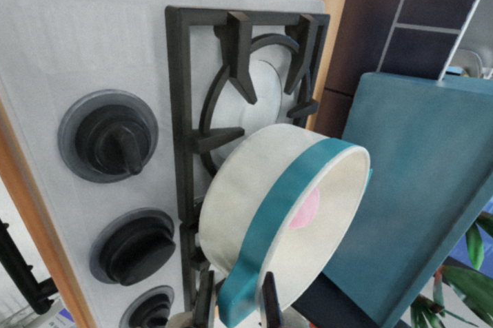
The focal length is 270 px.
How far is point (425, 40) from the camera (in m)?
0.213
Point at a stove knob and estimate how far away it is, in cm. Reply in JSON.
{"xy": [103, 130], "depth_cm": 12.2}
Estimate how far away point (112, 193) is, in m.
0.153
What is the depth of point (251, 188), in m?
0.143
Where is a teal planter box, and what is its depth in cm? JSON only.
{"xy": [440, 151], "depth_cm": 19.9}
